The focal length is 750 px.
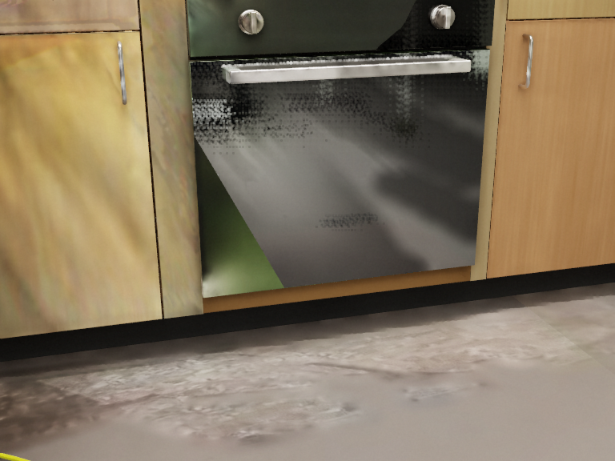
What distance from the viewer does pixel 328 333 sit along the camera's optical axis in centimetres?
165.0

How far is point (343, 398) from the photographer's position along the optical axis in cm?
139.8

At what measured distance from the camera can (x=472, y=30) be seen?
147.2cm

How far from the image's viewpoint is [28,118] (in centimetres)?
132.7

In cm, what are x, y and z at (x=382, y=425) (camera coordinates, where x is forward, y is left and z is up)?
(131.6, -13.2, -34.3)

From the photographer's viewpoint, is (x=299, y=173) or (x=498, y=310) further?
(x=498, y=310)

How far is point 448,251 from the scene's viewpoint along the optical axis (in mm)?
1621

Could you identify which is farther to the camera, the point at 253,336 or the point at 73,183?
the point at 253,336

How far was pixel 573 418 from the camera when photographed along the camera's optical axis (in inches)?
52.48

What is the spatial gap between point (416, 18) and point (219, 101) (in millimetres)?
412

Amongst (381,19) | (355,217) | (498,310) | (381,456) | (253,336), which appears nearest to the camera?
(381,456)

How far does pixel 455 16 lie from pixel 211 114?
0.509m

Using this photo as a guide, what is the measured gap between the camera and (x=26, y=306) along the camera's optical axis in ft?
4.703

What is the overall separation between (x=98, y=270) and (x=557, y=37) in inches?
41.18

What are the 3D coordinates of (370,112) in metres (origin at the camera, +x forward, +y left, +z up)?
(1.471, -0.123, 0.232)

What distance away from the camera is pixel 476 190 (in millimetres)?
1592

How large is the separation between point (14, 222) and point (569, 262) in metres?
1.211
